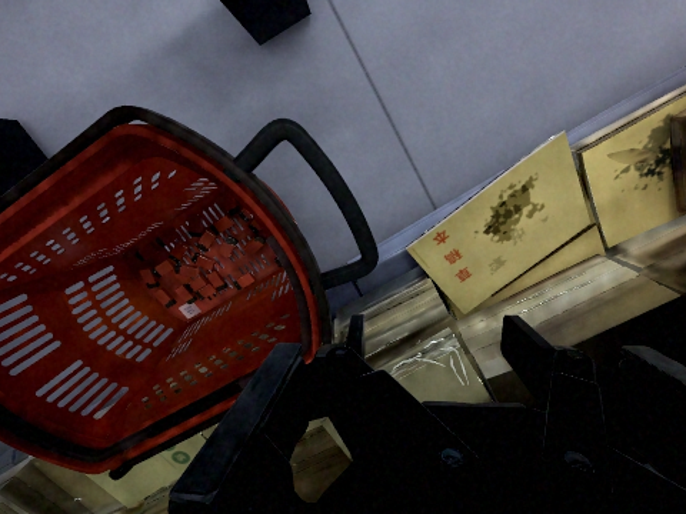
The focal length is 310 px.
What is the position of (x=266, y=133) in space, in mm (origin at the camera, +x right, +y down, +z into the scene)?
(-68, -113, 285)

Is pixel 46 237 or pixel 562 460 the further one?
pixel 46 237

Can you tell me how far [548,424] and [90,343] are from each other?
0.686 metres

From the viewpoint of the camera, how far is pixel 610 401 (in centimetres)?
9.7

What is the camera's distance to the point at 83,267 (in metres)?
0.566

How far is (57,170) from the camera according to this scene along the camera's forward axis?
0.302m

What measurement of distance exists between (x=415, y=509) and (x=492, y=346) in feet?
1.478

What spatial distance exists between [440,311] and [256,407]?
0.388 meters

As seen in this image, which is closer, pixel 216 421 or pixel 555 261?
pixel 216 421

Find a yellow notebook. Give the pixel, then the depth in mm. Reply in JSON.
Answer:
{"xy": [520, 226], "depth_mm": 461}

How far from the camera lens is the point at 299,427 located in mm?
109

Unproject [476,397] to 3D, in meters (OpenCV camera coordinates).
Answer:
(0.144, 0.150, 0.318)

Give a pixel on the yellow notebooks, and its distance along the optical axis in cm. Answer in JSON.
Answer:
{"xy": [609, 163], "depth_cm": 42.1}

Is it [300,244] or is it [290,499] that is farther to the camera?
[300,244]

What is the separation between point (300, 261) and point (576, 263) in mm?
460

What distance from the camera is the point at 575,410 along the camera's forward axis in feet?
0.246

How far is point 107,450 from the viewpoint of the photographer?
1.457ft

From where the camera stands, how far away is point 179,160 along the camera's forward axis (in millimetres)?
324

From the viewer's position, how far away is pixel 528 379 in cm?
12.4
